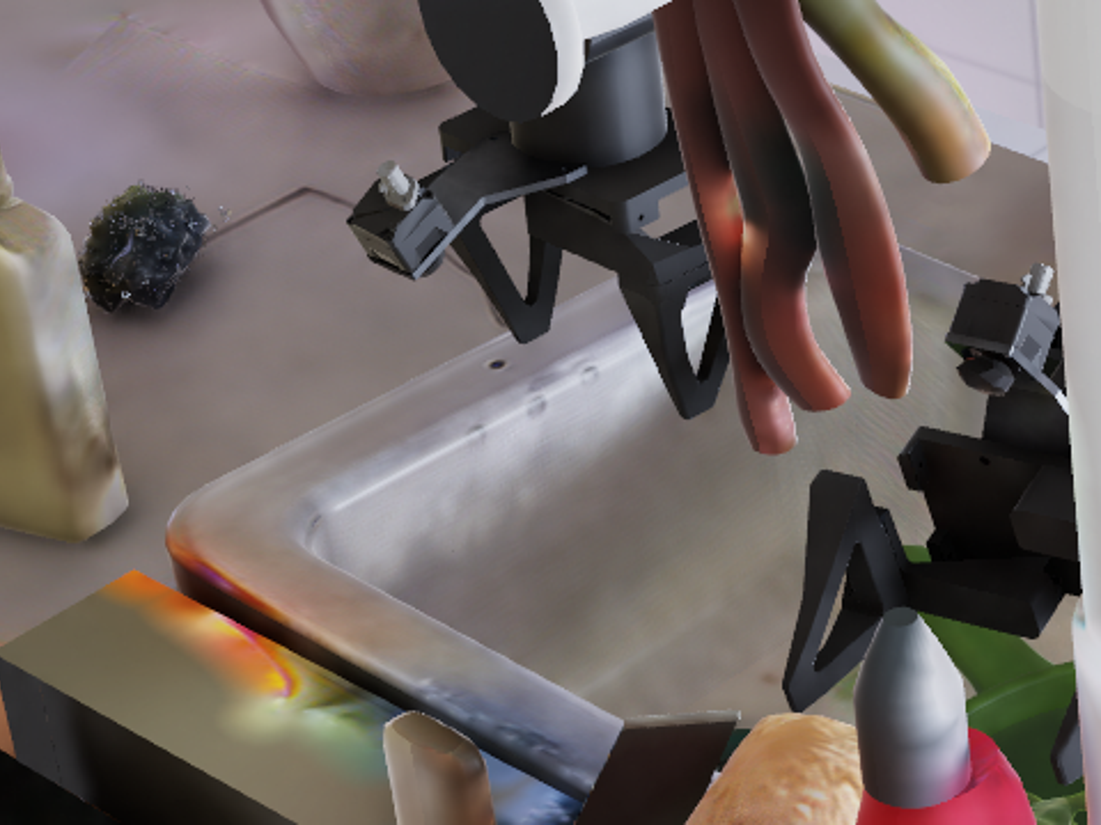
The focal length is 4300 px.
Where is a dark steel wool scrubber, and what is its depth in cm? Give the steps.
Pixel: (122, 246)
Edge pixels: (96, 217), (178, 277)
Size in pixels = √((178 − 96)² + (277 − 217)²) = 102 px
Real size ≈ 4.7 cm
Depth = focal length × real size ÷ size in pixels = 4300 × 4.7 ÷ 102 = 198.1 cm
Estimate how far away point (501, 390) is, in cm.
168.3
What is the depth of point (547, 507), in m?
1.71
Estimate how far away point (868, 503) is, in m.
1.46
